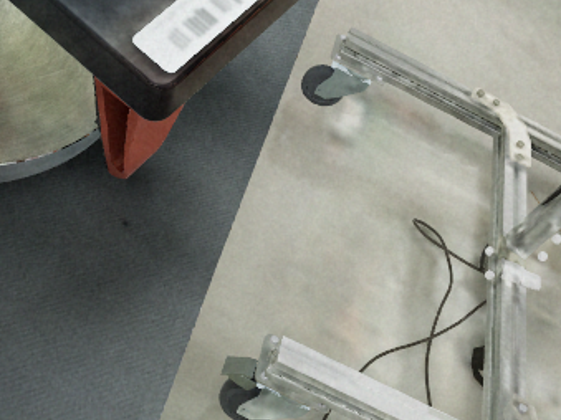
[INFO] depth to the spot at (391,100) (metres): 2.01
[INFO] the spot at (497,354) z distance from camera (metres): 1.49
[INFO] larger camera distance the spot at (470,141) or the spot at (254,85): spot at (470,141)
